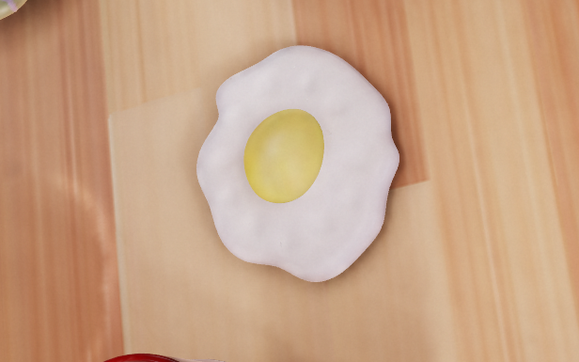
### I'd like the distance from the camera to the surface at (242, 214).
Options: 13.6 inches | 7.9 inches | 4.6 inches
13.6 inches

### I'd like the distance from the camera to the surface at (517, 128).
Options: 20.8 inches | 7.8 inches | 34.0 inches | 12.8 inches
12.8 inches

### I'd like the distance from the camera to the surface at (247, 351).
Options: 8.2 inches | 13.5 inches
13.5 inches

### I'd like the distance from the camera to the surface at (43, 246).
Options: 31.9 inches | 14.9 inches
14.9 inches

